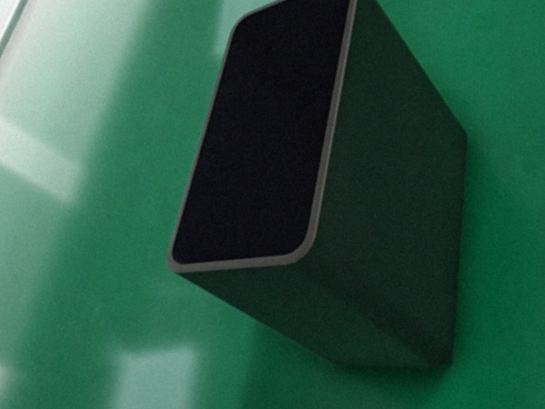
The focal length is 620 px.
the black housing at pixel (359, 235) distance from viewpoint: 9.3 centimetres
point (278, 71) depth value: 13.0 centimetres
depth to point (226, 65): 11.7 centimetres
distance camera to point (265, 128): 12.4 centimetres
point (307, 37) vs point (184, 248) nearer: point (184, 248)
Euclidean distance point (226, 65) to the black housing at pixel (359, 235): 4.4 centimetres
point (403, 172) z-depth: 10.8 centimetres
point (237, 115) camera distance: 11.7 centimetres
